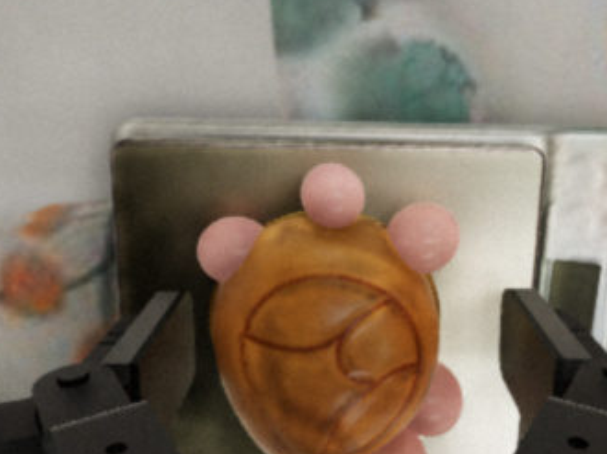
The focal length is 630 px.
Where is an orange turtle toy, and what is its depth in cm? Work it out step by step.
Position in the image: (289, 368)
Endpoints: (209, 321), (439, 316)
Size in pixels = √((439 - 209)² + (321 - 316)²) = 230 px
Real size ≈ 4.9 cm
Distance = focal length · real size / size in pixels = 630 · 4.9 / 230 = 13.4 cm
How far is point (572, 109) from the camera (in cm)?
16.0
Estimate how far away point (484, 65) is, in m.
0.16
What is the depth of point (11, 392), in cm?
17.2
